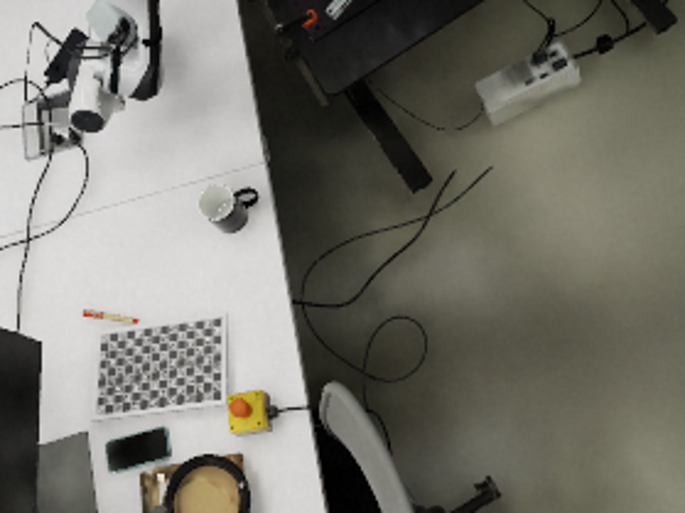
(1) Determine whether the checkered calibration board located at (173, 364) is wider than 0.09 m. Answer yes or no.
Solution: Yes.
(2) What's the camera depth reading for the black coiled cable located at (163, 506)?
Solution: About 2.09 m.
